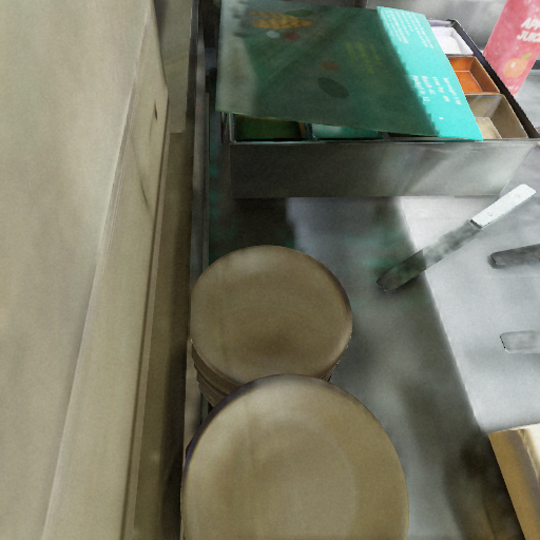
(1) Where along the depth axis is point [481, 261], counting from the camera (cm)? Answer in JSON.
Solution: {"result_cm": 54.4}
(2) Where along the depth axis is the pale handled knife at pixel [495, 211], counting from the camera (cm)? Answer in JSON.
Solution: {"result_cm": 57.5}
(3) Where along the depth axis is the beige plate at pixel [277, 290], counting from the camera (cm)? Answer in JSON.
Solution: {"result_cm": 37.4}
